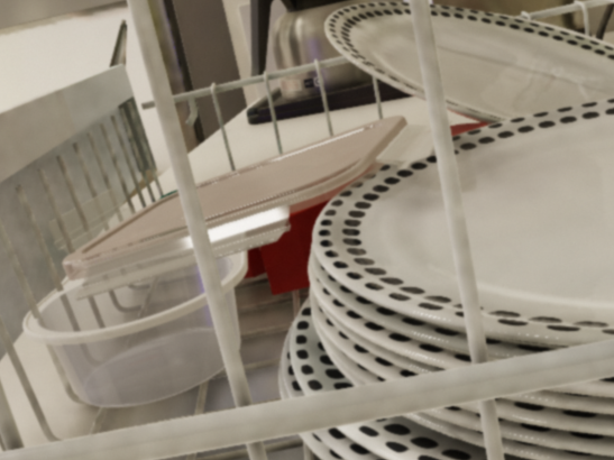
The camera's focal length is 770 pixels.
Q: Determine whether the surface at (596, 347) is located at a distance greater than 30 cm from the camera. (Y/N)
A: N.
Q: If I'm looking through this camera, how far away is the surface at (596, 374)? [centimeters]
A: 12.7
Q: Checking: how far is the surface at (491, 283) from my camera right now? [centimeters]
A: 23.6
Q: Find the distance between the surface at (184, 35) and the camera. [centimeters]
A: 138.9
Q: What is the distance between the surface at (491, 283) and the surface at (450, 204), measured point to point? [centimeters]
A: 10.8
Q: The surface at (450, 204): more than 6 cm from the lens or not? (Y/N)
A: Y.
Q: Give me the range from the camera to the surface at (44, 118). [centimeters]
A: 41.6
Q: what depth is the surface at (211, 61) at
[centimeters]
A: 139.6
